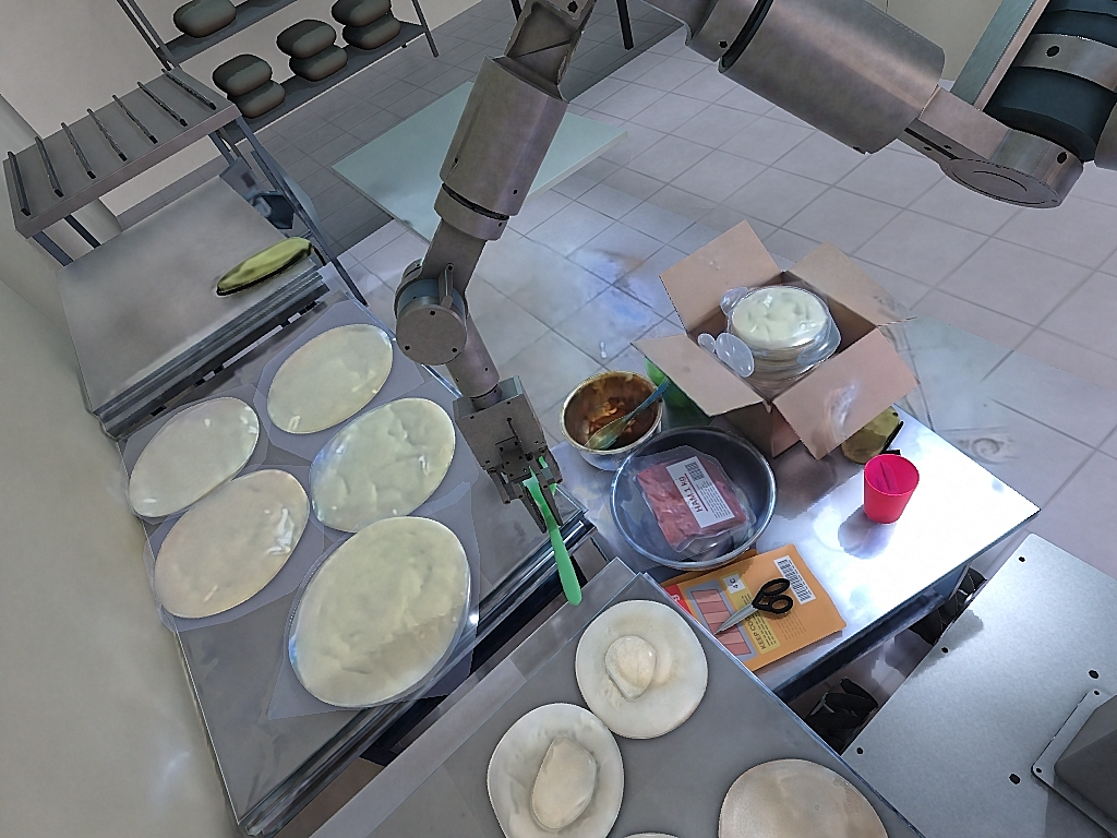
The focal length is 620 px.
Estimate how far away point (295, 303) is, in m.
1.502
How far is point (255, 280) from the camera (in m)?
1.528
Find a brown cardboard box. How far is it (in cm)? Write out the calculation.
Position in the image: (860, 306)
Opposite edges: (686, 257), (873, 418)
Apparent span = √((873 - 686)² + (418 - 257)²) = 247 px
Real span ≈ 44.1 cm
Distance from the camera = focal length × real span / apparent span = 620 × 44.1 / 247 = 110.7 cm
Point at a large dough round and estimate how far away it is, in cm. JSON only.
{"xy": [360, 486], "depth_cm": 108.5}
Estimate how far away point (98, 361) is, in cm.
152.9
